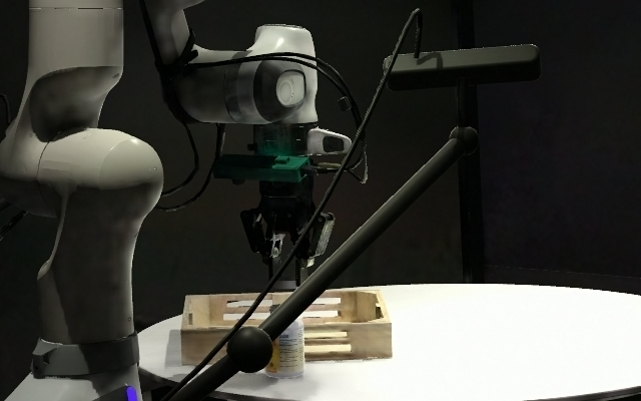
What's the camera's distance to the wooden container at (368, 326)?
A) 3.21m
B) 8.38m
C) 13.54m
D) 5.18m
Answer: A
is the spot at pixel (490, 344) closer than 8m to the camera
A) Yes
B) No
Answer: A
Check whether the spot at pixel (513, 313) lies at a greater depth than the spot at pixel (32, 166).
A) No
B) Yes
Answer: B
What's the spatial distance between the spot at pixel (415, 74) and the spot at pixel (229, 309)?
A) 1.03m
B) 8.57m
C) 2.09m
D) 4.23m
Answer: A
